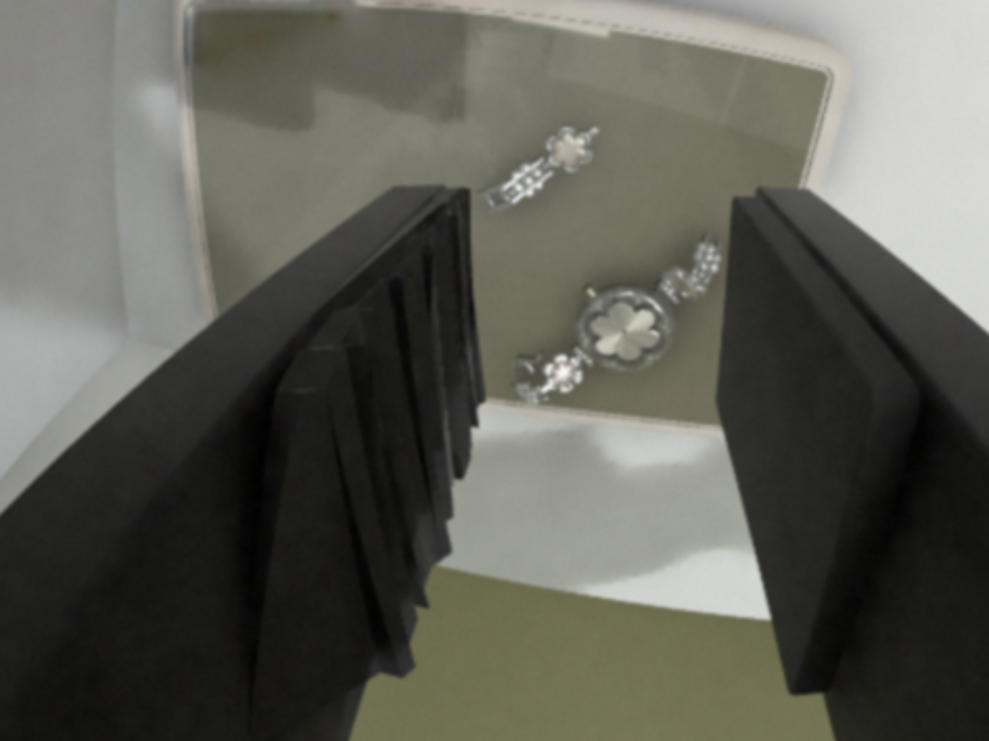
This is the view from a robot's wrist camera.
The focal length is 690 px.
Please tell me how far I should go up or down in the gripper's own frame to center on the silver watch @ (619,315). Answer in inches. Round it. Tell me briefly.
Go 2 inches down.
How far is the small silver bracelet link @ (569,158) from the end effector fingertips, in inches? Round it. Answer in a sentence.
The gap between the jaw tips and the small silver bracelet link @ (569,158) is about 4 inches.
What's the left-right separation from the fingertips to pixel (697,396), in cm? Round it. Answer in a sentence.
Relative to the jaws, the side-to-side position of pixel (697,396) is 3 centimetres right.
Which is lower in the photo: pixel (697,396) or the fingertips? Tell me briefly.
Pixel (697,396) is lower in the photo.
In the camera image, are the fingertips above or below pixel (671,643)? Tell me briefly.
In the camera image, the fingertips are above pixel (671,643).
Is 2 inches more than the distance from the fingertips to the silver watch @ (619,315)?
No.
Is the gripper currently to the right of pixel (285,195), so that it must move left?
Yes.
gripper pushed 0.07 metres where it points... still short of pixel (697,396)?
Yes.
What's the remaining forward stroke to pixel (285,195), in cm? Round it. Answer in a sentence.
Only counting the approach direction, pixel (285,195) is forward of the fingertip plane by 11 centimetres.
